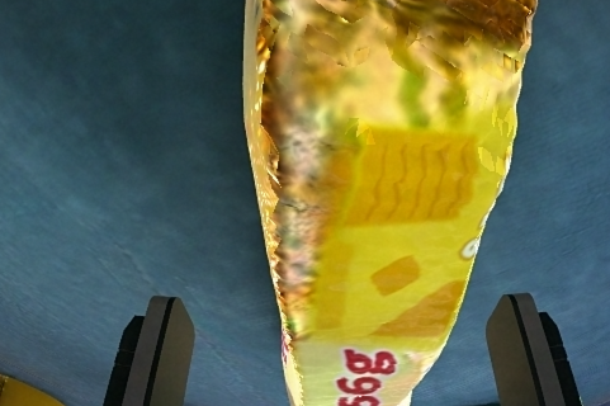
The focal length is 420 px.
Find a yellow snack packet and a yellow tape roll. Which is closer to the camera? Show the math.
Yellow snack packet: at (356, 95), depth ≈ 5.2 cm
Yellow tape roll: at (24, 401), depth ≈ 27.8 cm
Depths: 5.2 < 27.8
Closer to the camera: yellow snack packet
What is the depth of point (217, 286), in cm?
16.9
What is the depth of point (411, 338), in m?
0.093
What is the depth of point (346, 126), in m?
0.053
